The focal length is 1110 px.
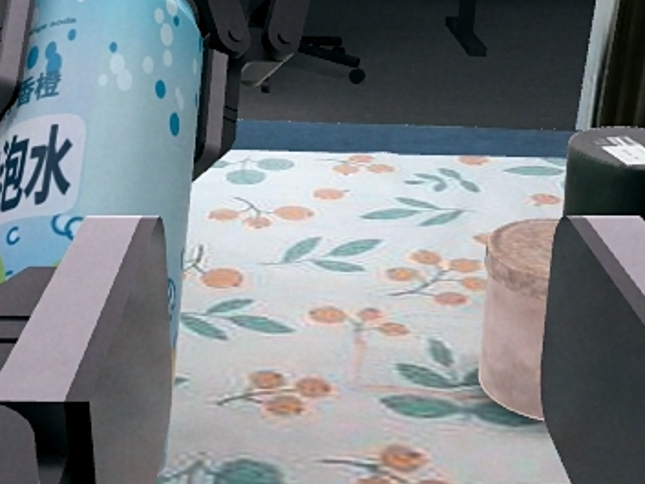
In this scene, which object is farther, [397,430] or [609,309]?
[397,430]

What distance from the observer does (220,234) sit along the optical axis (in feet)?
2.414

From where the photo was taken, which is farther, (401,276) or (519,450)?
(401,276)

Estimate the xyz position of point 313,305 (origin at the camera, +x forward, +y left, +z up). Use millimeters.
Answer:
(640, 5, -37)

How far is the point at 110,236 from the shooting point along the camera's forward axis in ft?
0.312

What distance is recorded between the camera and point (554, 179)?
865 mm

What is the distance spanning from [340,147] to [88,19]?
2.077 ft

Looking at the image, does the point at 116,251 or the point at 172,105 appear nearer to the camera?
the point at 116,251

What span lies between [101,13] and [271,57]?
7.1 cm

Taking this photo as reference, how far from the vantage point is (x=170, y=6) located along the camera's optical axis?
31.9cm

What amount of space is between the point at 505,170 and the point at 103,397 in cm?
82.6

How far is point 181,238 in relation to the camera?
304mm

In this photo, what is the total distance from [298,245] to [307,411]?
0.682 ft

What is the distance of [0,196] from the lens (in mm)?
292

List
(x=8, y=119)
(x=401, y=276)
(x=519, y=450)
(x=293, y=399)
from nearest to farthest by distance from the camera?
(x=8, y=119), (x=519, y=450), (x=293, y=399), (x=401, y=276)

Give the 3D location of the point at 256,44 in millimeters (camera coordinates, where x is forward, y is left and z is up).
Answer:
(360, 21, 64)

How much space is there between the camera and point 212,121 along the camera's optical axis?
33.5 cm

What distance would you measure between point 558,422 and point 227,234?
63.8 cm

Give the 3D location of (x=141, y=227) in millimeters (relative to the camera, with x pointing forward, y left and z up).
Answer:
(97, 16, 1)

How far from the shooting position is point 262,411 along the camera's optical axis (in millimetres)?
529

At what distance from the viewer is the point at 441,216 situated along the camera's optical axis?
78.2 centimetres

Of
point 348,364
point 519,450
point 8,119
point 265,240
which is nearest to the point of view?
point 8,119

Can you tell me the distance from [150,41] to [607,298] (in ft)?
0.787
